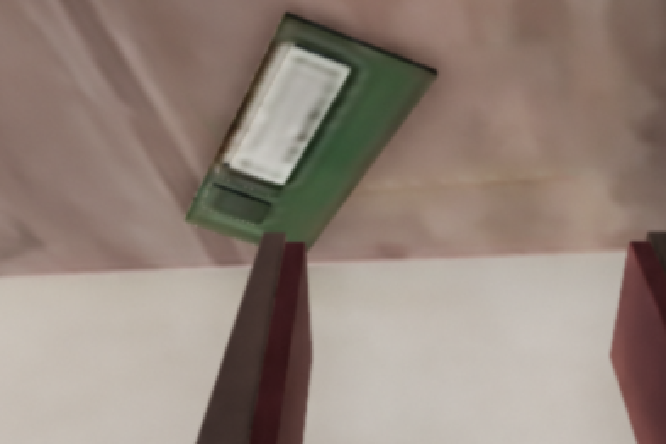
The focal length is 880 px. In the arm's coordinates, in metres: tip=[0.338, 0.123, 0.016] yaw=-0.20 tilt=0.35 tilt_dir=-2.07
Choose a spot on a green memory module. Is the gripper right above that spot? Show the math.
Green memory module: at (277, 180)
Spot straight below the gripper: (476, 98)
Error right in the picture ≈ -0.041 m
Error up in the picture ≈ -0.026 m
Picture right, in the arm's axes = (cos(yaw), sin(yaw)) = (cos(-0.20), sin(-0.20)) = (0.980, -0.199)
Picture up, in the arm's axes = (-sin(yaw), cos(yaw)) = (0.199, 0.980)
Move = error right * picture right + error up * picture up = -0.041 * (0.980, -0.199) + (-0.026) * (0.199, 0.980) = (-0.045, -0.017) m
New position = tip + move = (0.338, 0.123) + (-0.045, -0.017) = (0.293, 0.106) m
Distance to move = sqrt((-0.045)^2 + (-0.017)^2) = 0.048 m
Lined up (within 0.02 m)? 0.048 >= 0.02, so no
